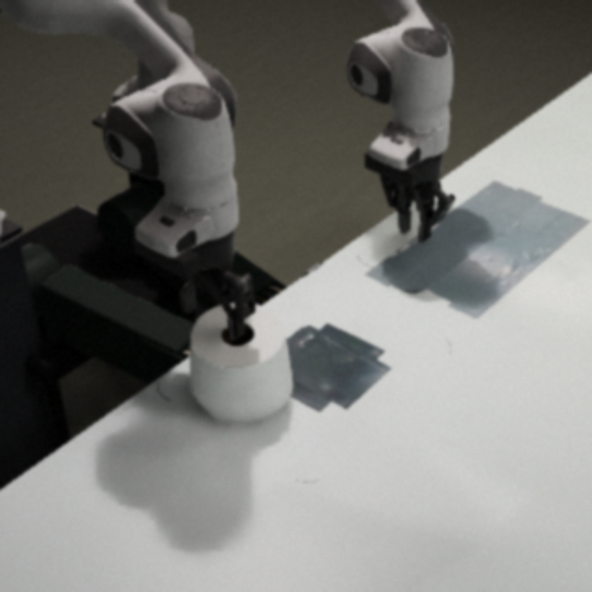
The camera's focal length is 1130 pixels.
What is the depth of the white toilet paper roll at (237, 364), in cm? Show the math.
Actual span ≈ 13.1 cm
Edges: (191, 364), (290, 364)
Span in the image = 290 - 191 = 99 px
Distance from the camera = focal length × actual span / span in the image = 1130 × 13.1 / 99 = 149.5 cm
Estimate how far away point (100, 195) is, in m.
3.283
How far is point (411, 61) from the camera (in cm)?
161.1
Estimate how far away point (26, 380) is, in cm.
210.8
